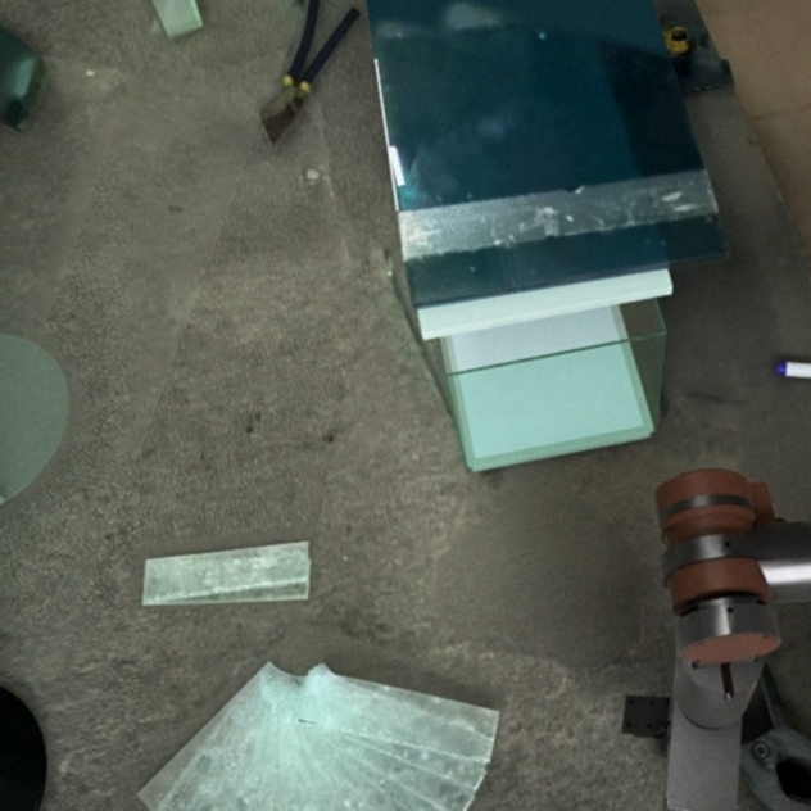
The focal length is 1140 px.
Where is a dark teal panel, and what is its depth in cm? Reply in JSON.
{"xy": [526, 75], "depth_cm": 101.1}
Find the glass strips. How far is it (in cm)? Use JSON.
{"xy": [176, 572], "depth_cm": 99.6}
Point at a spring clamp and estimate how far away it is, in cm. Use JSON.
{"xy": [771, 774], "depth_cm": 85.5}
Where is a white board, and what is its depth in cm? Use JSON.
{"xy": [575, 298], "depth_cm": 89.6}
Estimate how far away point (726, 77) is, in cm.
124.8
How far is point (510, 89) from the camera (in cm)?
100.4
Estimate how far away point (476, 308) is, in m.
0.898
